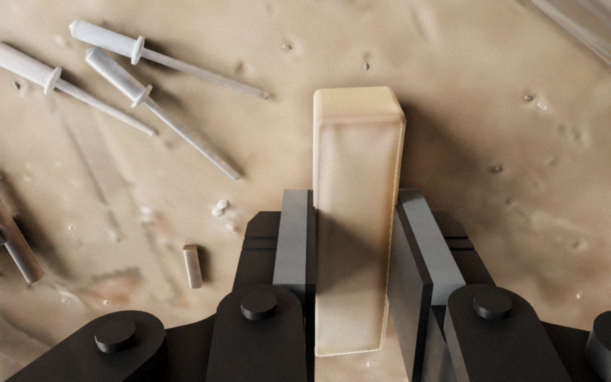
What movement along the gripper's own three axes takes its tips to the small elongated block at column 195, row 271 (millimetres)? 38 millimetres to the left, 19 millimetres down and 17 millimetres forward from the fingertips.
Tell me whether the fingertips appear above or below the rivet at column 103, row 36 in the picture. In the picture, the fingertips are below the rivet at column 103, row 36.
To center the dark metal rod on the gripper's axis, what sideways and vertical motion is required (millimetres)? Jog 81 millimetres to the left and 10 millimetres down.
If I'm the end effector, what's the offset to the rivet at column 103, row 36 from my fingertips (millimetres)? Shift 51 millimetres to the left, 40 millimetres up and 15 millimetres forward.
